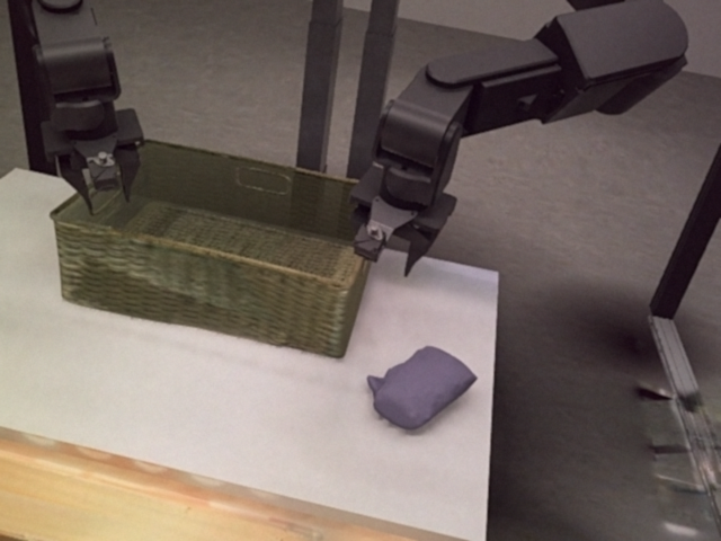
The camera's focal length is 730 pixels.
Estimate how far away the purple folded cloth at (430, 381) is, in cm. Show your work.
True span: about 11.8 cm
Edge pixels: (375, 411), (465, 364)
Apparent span = sqrt((465 - 375)^2 + (411 - 364)^2) = 102 px
Distance = focal length * true span / apparent span = 730 * 11.8 / 102 = 84.5 cm
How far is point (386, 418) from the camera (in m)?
0.827
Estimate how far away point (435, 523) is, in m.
0.728
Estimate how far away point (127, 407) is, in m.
0.801
